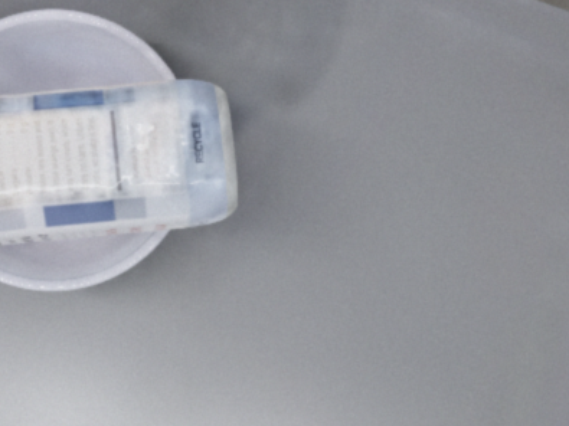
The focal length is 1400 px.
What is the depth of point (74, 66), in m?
0.678
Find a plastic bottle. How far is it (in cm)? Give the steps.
Pixel: (65, 163)
Edge pixels: (6, 94), (18, 243)
Span in the image = √((18 − 6)² + (243 − 94)²) = 149 px
Real span ≈ 6.2 cm
Depth = focal length × real span ÷ span in the image = 1400 × 6.2 ÷ 149 = 58.3 cm
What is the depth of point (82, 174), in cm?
57.2
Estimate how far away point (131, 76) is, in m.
0.668
